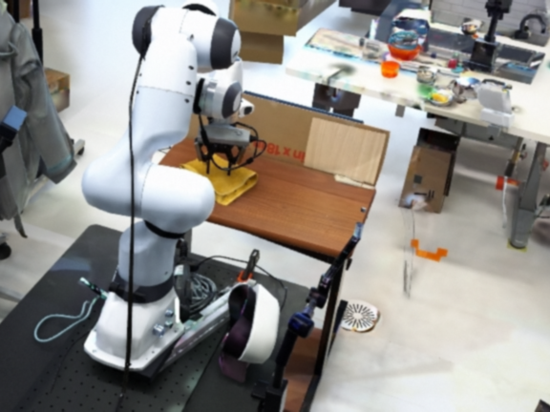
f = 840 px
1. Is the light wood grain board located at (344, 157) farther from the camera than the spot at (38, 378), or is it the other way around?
The light wood grain board located at (344, 157) is further.
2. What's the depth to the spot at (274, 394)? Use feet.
It's 6 feet away.
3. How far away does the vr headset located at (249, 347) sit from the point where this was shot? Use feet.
Estimated at 6 feet.
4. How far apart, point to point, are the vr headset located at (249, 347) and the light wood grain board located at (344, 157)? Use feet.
Best guess: 3 feet.
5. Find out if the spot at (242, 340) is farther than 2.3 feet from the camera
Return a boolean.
True
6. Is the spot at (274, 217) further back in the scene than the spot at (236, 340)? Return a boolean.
True
